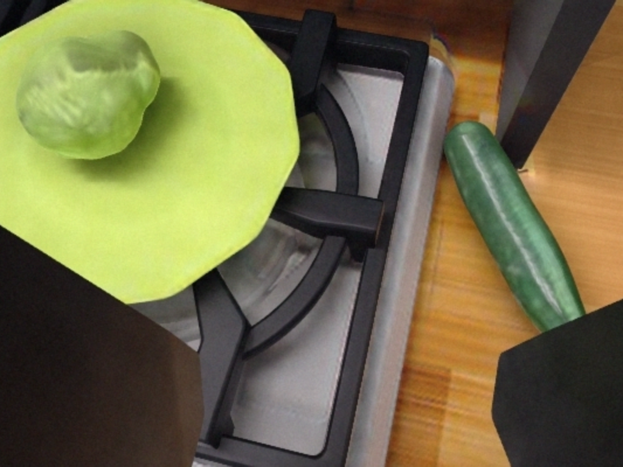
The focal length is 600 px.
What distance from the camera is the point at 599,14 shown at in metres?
0.131

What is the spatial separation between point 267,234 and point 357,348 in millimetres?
42

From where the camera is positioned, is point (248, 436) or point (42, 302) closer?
point (42, 302)

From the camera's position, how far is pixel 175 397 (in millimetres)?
73

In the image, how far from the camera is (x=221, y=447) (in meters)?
0.146

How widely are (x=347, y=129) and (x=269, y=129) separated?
2.6 centimetres

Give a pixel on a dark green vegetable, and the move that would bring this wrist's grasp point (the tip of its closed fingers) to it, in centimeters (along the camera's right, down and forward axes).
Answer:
(517, 216), offset (5.3, -2.7, 8.1)

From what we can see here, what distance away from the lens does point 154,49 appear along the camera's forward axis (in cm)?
17.5

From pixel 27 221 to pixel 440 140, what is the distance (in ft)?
0.403

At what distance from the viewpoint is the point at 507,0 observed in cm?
22.2

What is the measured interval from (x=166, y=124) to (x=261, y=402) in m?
0.080

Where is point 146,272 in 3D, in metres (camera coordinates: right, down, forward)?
(-0.040, 0.010, 0.146)

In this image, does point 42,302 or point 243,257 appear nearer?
point 42,302

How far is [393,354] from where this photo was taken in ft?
0.538

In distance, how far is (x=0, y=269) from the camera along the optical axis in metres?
0.036

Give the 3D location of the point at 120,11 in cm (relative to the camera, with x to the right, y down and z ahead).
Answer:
(-5.6, -6.5, 17.7)

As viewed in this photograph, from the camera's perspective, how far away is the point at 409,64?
18.6 centimetres
